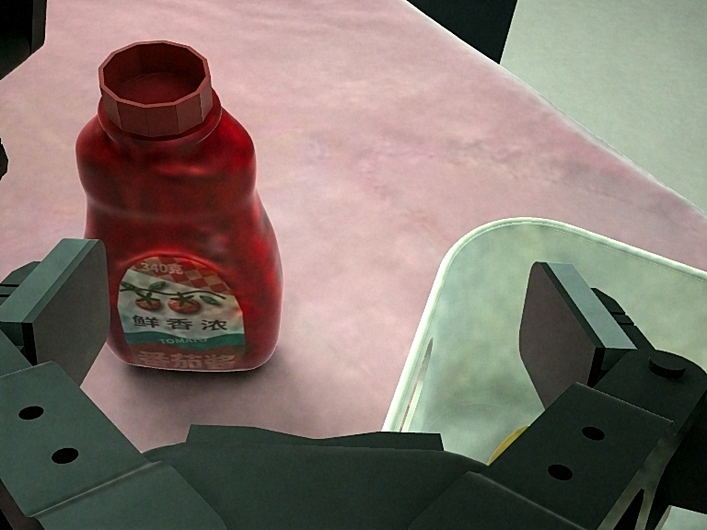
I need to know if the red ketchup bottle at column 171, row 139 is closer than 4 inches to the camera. No.
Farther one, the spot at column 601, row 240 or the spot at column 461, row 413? The spot at column 461, row 413.
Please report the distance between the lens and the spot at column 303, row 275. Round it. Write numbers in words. Fifteen inches.
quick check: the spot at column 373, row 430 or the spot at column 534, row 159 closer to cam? The spot at column 373, row 430.
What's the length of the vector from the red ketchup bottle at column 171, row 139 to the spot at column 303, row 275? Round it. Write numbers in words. Six inches.
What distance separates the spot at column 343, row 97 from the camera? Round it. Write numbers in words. Nineteen inches.
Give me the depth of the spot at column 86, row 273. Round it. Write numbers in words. Five inches.
